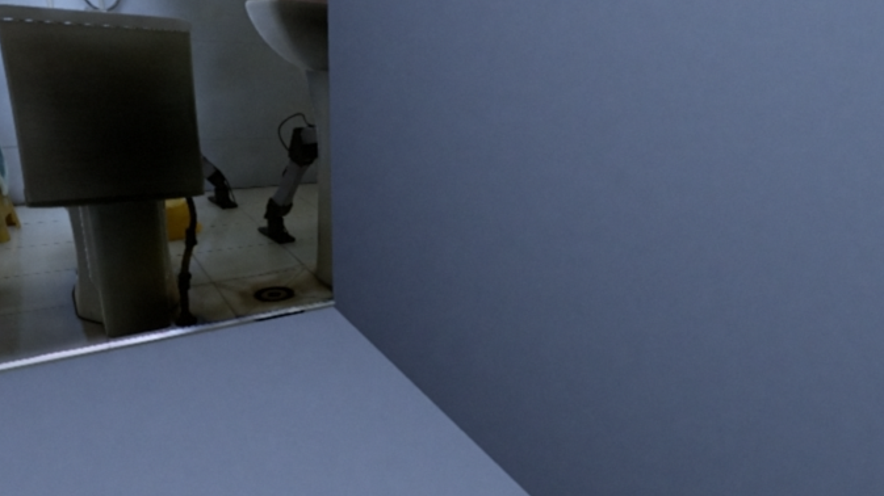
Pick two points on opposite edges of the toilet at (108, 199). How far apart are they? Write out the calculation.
True size ≈ 73.3 cm
Edges: (92, 25), (122, 336)
Size in the image = sqrt((122 - 92)^2 + (336 - 25)^2) = 312 px
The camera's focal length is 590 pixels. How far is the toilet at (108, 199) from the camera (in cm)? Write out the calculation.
Distance = focal length * true size / size in the image = 590 * 73.3 / 312 = 138.6 cm
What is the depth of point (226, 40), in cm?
273.6
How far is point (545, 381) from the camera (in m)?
0.987
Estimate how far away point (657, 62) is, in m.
0.723
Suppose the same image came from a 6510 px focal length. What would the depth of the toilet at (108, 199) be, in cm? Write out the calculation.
Distance = focal length * true size / size in the image = 6510 * 73.3 / 312 = 1529.4 cm
